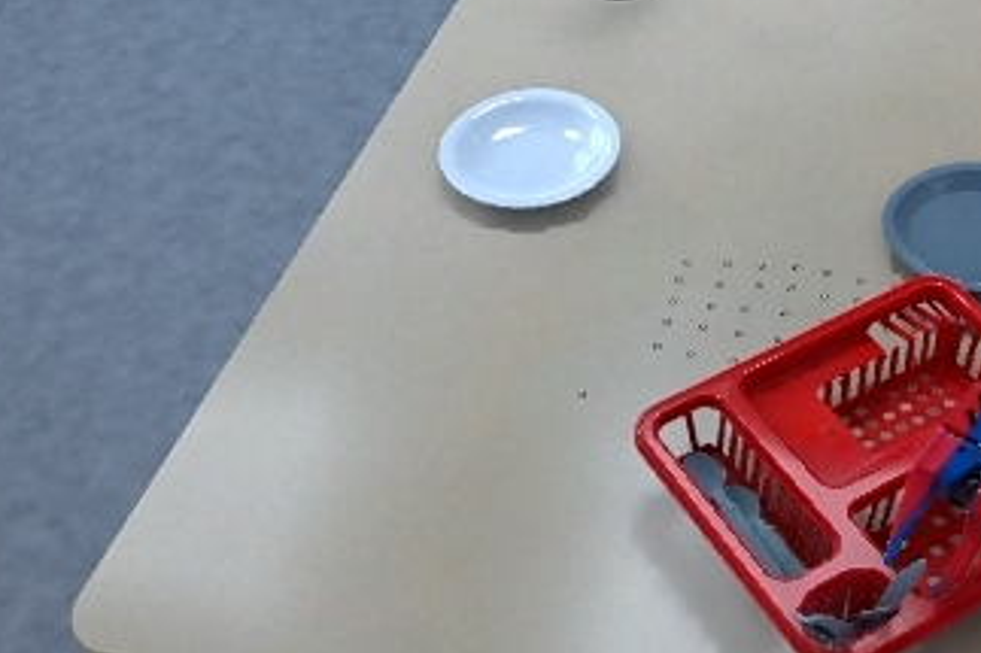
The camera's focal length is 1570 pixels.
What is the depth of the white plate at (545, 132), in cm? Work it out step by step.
True size ≈ 16.8 cm
Opposite edges: (441, 148), (618, 148)
Apparent size = 618 - 441 = 177 px
Distance = focal length · true size / apparent size = 1570 · 16.8 / 177 = 149.0 cm
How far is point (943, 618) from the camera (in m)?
1.062
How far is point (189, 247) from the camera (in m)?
2.520
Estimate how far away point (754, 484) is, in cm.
120.4
